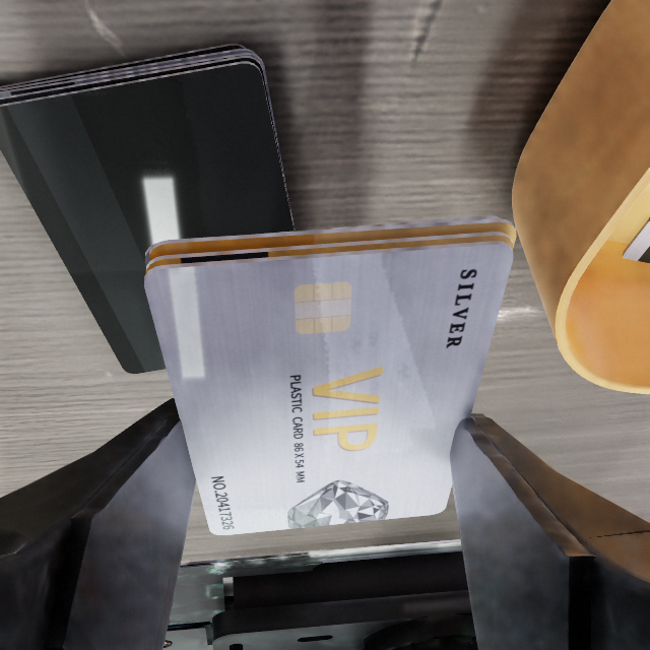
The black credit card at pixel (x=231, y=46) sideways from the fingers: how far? Left 20 mm
